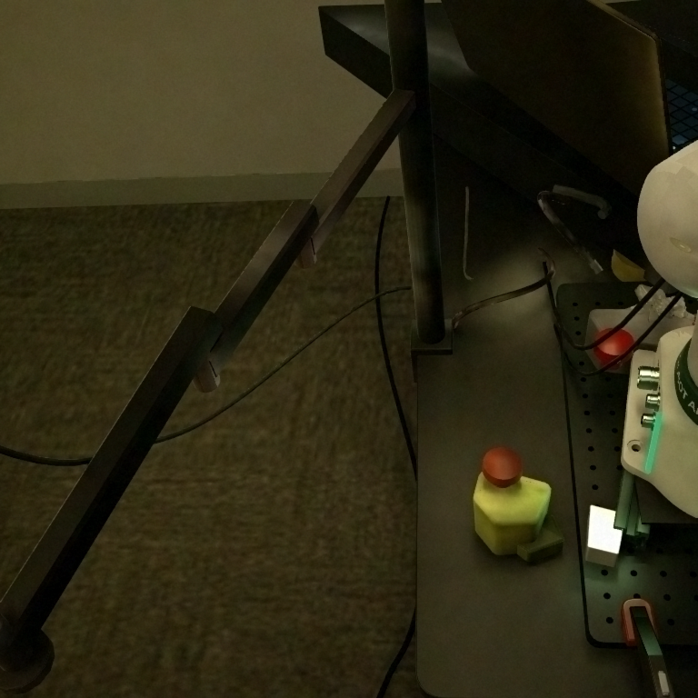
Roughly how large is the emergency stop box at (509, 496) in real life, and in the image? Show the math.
Real span: about 11.5 cm
Edges: (497, 448), (526, 561)
Span in pixels = sqrt((526 - 497)^2 + (561 - 448)^2) = 117 px
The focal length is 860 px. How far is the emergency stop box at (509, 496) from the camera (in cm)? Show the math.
Distance = focal length * real span / span in pixels = 860 * 11.5 / 117 = 84.5 cm
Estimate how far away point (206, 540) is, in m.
1.916
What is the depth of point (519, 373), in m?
0.980
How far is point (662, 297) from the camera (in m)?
0.939
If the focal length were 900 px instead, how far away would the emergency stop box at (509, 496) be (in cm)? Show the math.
Distance = focal length * real span / span in pixels = 900 * 11.5 / 117 = 88.5 cm
